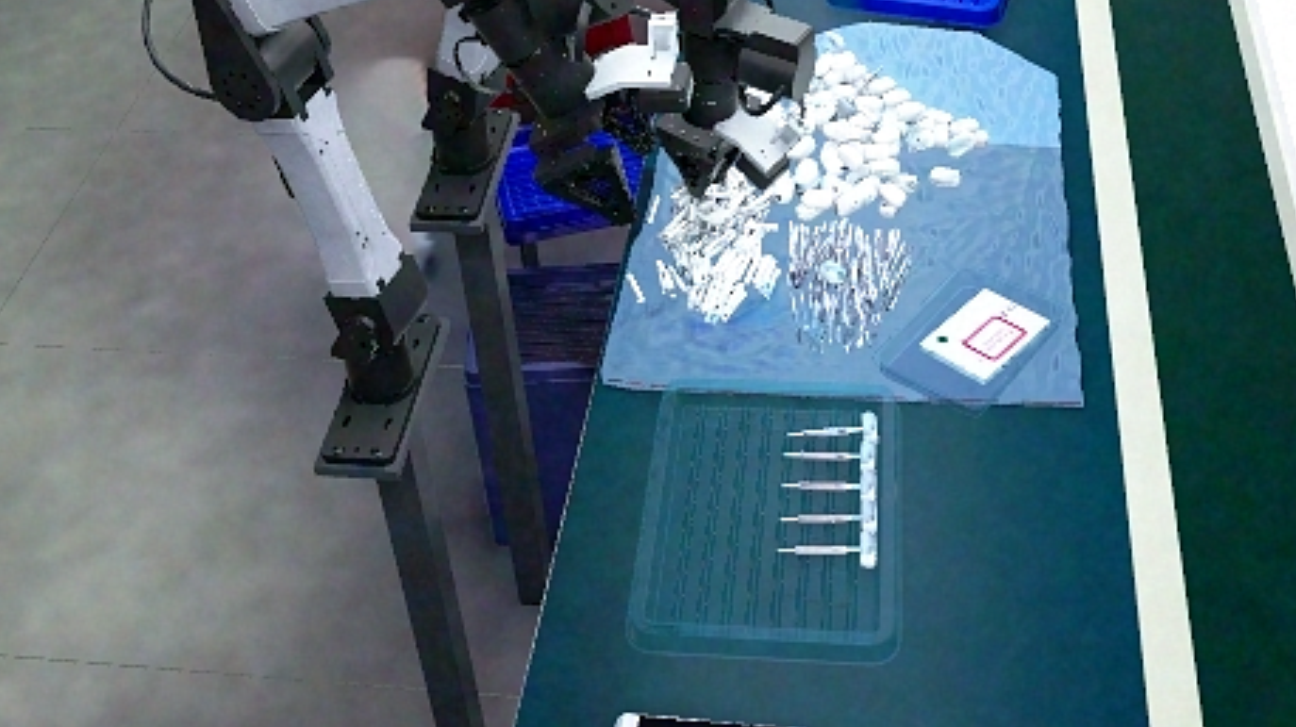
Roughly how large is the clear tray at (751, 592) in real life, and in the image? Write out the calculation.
Actual size ≈ 21.9 cm
Opposite edges: (642, 517), (899, 524)
Size in the image = sqrt((899 - 642)^2 + (524 - 517)^2) = 257 px
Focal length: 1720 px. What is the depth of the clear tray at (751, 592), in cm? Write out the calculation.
Distance from the camera = focal length * actual size / size in the image = 1720 * 21.9 / 257 = 146.6 cm
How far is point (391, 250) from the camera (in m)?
1.55
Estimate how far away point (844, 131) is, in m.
1.86
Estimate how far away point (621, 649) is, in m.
1.41
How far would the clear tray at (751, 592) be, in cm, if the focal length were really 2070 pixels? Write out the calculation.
Distance from the camera = focal length * actual size / size in the image = 2070 * 21.9 / 257 = 176.4 cm
